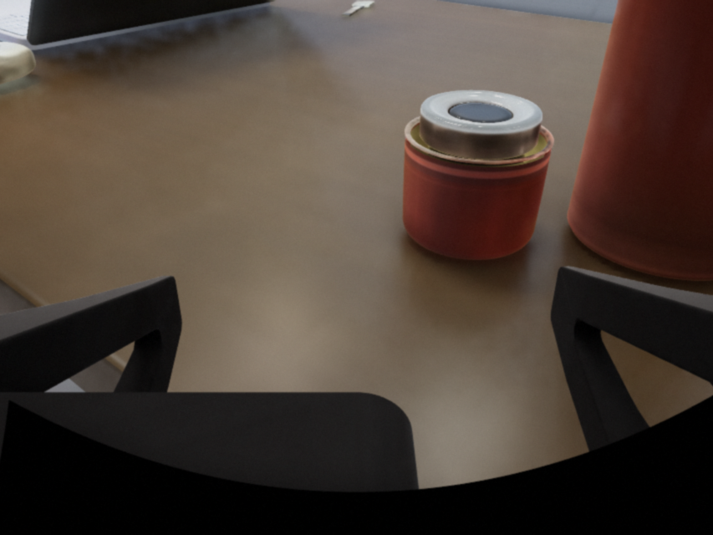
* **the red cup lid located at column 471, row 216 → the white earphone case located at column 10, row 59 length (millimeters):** 410
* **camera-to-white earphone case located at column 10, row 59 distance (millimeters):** 467
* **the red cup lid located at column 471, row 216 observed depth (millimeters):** 248
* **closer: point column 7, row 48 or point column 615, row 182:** point column 615, row 182
